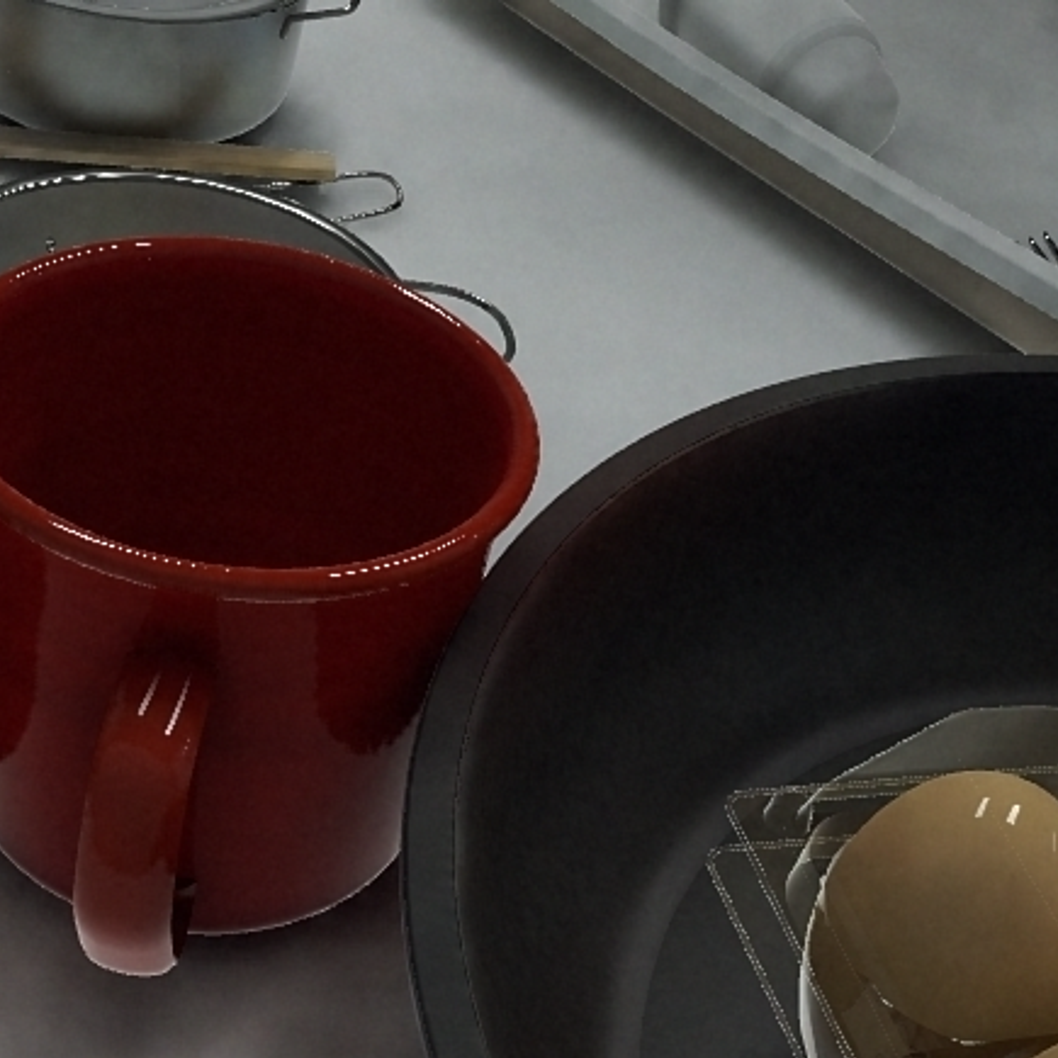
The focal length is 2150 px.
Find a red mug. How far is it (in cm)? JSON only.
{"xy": [244, 463], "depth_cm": 37.4}
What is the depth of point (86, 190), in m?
0.436
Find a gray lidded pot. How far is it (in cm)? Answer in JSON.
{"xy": [183, 69], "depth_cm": 51.0}
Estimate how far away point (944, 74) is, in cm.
64.6
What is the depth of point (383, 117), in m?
0.568
